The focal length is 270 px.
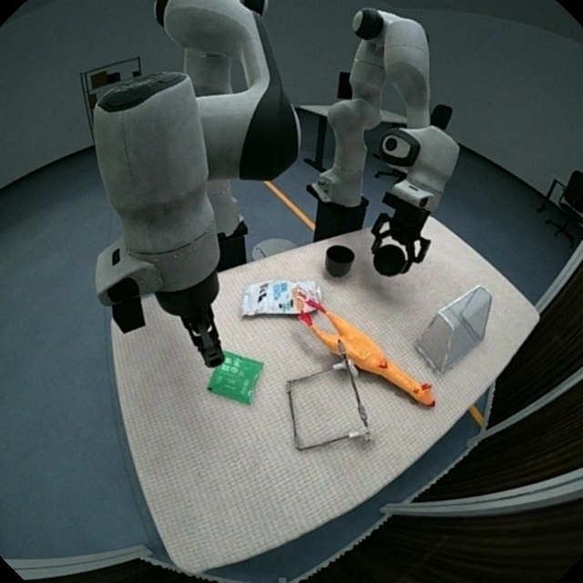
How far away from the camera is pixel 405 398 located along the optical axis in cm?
49.2

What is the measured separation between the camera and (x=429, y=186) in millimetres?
475

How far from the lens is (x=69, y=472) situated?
786 mm

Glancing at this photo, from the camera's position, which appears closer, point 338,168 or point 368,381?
point 368,381

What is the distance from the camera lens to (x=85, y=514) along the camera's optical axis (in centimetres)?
66.9

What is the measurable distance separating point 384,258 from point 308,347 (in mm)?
290

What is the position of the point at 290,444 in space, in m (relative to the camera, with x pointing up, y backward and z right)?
(-0.271, -0.430, -0.002)

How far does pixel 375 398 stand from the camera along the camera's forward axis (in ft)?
1.620

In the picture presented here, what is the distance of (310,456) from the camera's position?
41.4 centimetres

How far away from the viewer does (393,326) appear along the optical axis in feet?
2.025

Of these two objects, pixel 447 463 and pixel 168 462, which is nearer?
pixel 168 462

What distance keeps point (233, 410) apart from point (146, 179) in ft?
1.423

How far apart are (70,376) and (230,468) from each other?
54.60 inches

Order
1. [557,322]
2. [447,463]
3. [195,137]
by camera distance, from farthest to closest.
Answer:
[447,463] → [557,322] → [195,137]

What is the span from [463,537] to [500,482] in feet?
0.640

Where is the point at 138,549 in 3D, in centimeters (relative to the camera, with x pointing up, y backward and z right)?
(-101.1, -58.9, -59.7)

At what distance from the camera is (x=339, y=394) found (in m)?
0.499
